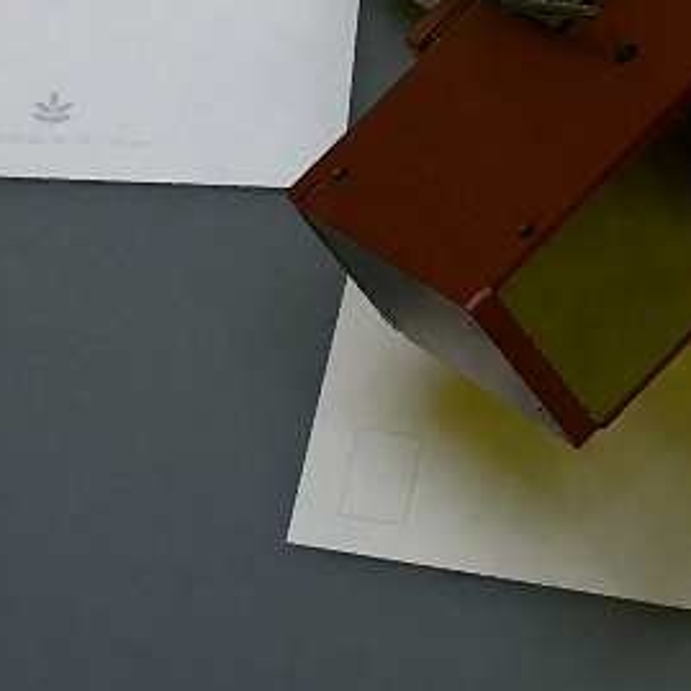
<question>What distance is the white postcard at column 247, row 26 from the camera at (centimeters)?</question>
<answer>80.3</answer>
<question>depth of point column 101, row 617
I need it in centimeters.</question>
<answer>75.0</answer>
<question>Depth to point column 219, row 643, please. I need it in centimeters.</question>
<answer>74.6</answer>
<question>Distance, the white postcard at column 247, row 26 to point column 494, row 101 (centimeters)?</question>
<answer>13.4</answer>
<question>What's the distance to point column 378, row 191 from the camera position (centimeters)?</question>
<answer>68.4</answer>
